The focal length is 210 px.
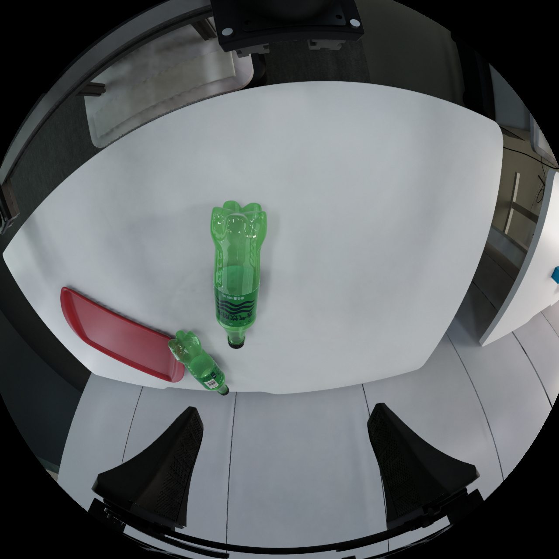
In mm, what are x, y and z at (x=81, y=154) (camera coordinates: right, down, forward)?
(-1197, -753, 674)

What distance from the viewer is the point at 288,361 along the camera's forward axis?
45.2 centimetres

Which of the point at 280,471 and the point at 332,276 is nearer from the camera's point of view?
the point at 332,276

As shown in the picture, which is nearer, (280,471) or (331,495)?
(331,495)

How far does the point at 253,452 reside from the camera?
1.422 feet

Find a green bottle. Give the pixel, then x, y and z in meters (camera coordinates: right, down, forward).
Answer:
[234,294], at (-0.054, 0.017, 0.243)

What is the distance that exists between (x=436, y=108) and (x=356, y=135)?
5.26 inches

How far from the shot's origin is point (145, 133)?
0.568ft

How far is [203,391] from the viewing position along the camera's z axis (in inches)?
23.88

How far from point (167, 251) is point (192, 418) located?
0.253 metres

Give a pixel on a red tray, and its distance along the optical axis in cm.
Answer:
[162,364], 47.8 cm

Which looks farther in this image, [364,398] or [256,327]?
[364,398]

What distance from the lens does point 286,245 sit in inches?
10.85

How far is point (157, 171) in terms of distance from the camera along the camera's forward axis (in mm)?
206

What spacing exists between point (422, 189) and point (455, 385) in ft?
2.107

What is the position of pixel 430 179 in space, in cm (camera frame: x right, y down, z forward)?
(20.7, -13.7, 20.8)

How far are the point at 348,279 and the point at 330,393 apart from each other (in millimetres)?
421

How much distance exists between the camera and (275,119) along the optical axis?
17.9 centimetres

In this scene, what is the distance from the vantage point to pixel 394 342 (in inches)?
16.65
